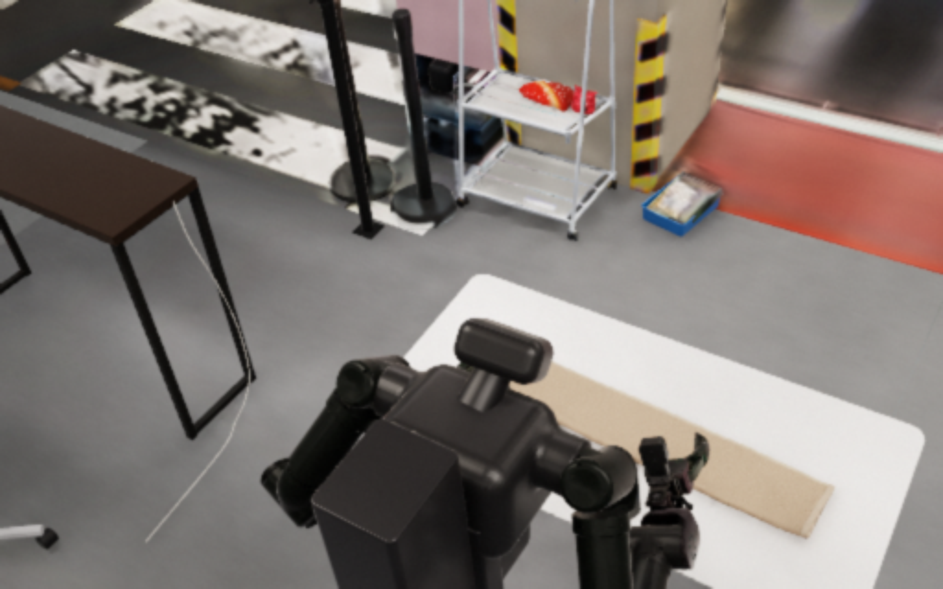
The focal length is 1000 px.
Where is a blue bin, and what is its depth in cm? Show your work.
Location: (684, 208)
Opposite edges: (655, 225), (707, 182)
Span in pixels = √((707 − 655)² + (225 − 182)²) = 67 px
Physical span ≈ 27.4 cm
Distance from the camera = focal length × physical span ÷ span in pixels = 1000 × 27.4 ÷ 67 = 409.0 cm
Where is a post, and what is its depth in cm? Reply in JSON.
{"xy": [424, 218], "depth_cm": 421.7}
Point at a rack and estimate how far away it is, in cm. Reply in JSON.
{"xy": [560, 194], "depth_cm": 419.0}
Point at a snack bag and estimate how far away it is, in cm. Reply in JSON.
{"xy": [558, 91], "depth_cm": 395.9}
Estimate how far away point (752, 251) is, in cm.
396.4
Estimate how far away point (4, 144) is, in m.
3.222
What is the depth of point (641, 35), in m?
3.804
